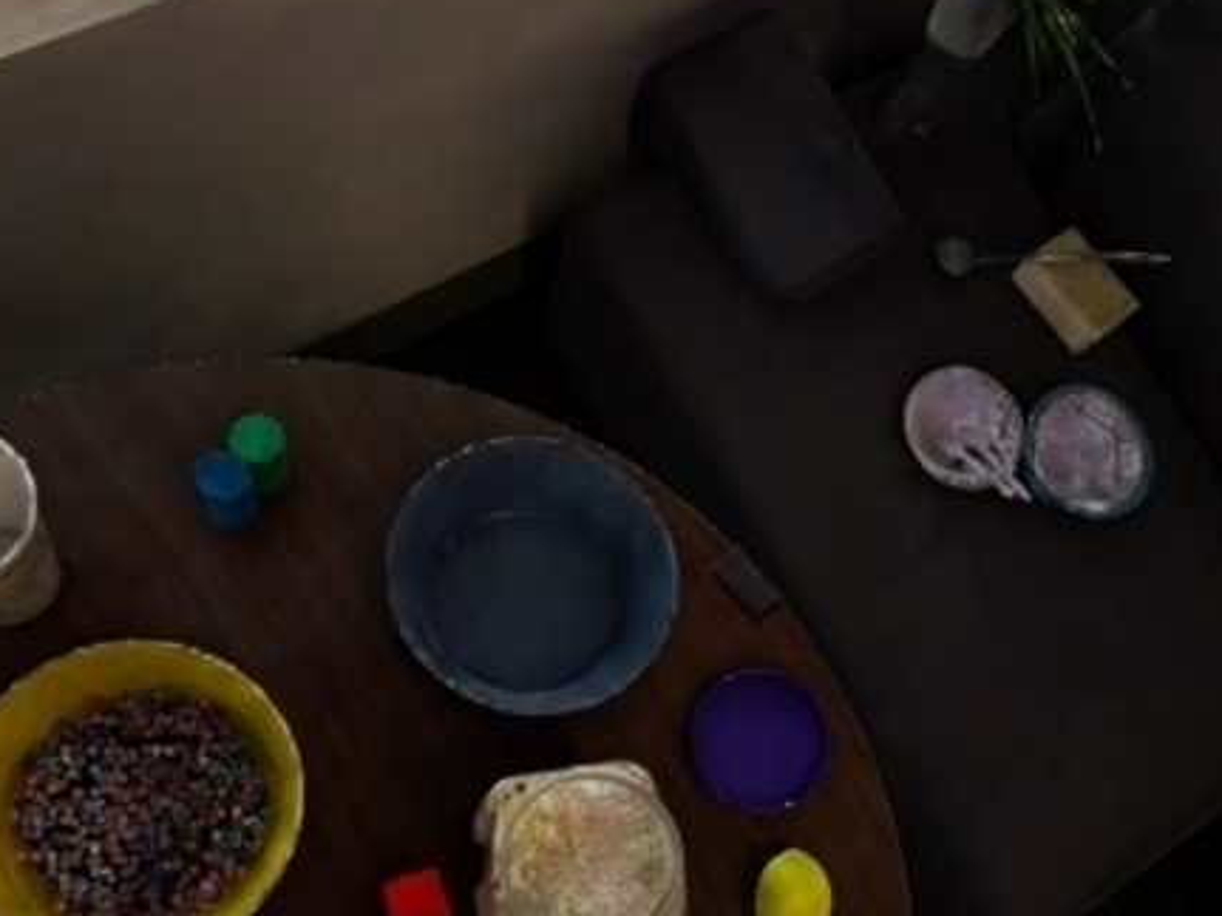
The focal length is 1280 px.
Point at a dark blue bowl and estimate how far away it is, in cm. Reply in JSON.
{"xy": [588, 568], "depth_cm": 83.5}
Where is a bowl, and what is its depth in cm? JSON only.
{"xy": [1078, 426], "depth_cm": 171.5}
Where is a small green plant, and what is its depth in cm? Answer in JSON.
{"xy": [982, 12], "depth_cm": 149.9}
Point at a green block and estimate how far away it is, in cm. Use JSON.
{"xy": [253, 449], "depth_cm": 74.7}
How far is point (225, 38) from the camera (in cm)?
117.8
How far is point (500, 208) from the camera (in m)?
1.792
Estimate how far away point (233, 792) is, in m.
0.727
